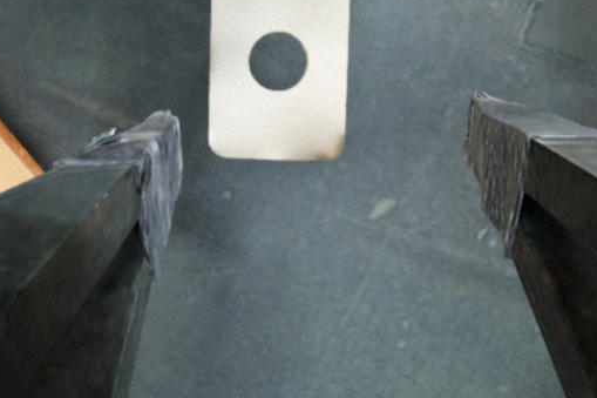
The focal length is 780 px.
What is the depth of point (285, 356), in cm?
25.8
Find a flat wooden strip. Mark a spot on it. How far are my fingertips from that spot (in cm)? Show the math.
Where the fingertips would meet: at (321, 114), depth ≈ 14.5 cm
Flat wooden strip: at (310, 117), depth ≈ 17.1 cm
Forward = object depth - fingertip depth = 17.1 - 14.5 = 2.6 cm
Right of the fingertips ≈ -0.1 cm
Down from the fingertips ≈ -0.1 cm
Total distance = √(forward² + right² + down²) = √(2.6² + (-0.1)² + (-0.1)²) = 2.6 cm
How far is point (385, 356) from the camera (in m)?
0.259
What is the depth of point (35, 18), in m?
0.240
